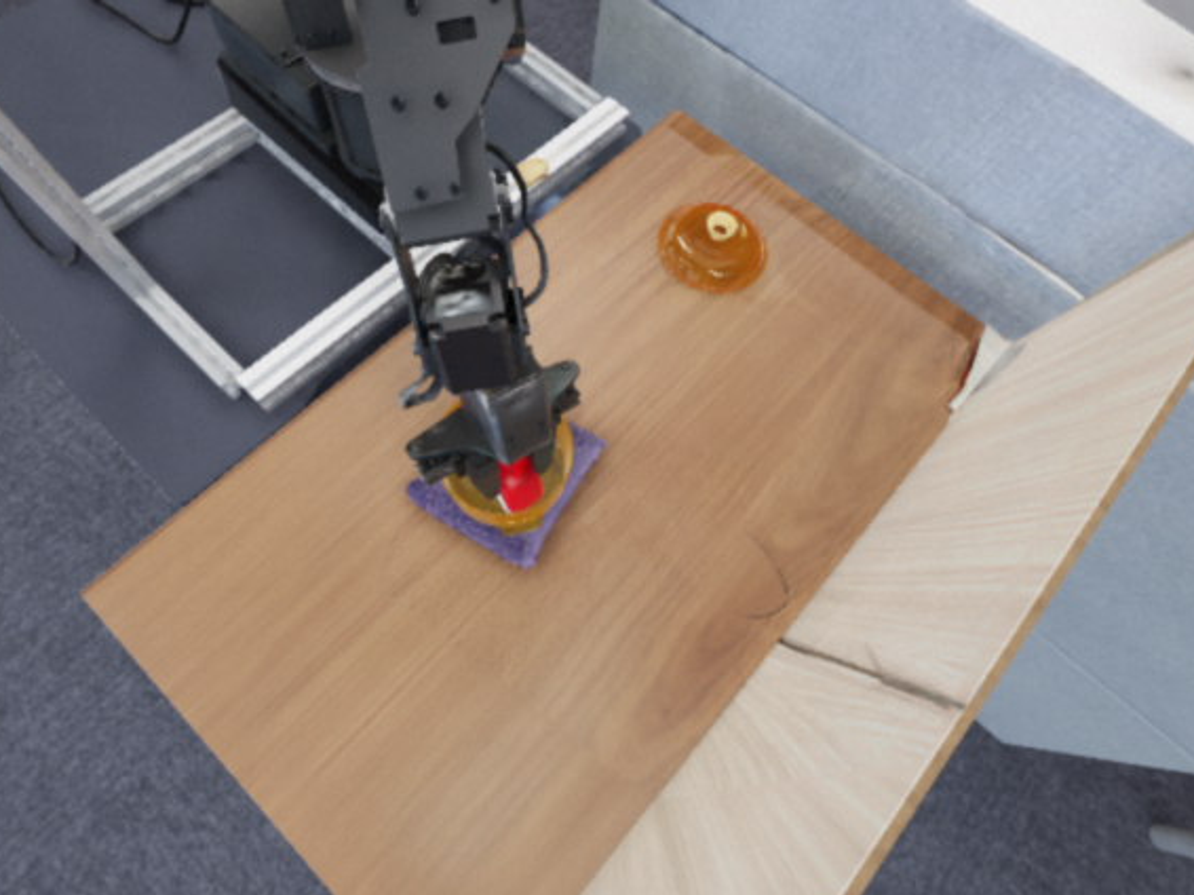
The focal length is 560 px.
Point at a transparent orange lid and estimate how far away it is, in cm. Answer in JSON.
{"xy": [718, 248], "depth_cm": 43.4}
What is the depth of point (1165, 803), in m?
1.016
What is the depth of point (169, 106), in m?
0.490
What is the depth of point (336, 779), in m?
0.323
